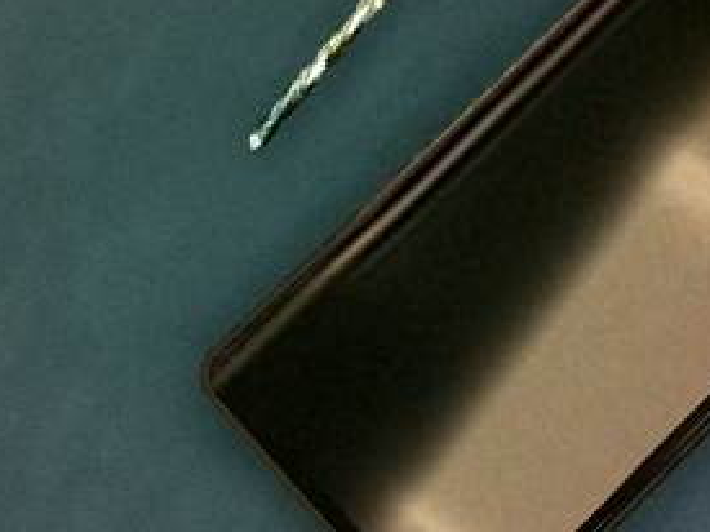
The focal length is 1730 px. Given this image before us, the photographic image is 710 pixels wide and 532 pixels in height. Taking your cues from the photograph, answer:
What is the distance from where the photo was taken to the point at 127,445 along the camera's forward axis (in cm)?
34.0

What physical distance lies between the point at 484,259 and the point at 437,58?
0.143ft

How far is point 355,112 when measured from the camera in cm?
34.6

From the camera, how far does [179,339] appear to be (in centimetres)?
34.2

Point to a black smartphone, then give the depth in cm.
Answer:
[659,114], 33.3 cm

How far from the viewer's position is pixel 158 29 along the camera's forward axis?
0.350 metres

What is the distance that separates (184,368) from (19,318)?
3.5 cm

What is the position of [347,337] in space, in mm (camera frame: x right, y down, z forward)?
(-2, 14, 331)

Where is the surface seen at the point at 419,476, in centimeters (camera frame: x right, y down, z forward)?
(1.2, 3.9, 32.8)

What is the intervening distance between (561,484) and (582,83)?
7.6cm

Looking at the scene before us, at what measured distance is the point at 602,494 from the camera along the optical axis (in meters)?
0.325

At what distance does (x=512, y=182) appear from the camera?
1.092 feet

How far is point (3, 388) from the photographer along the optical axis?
1.125ft

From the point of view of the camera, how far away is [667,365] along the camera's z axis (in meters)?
0.327

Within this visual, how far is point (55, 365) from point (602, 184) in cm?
11.3
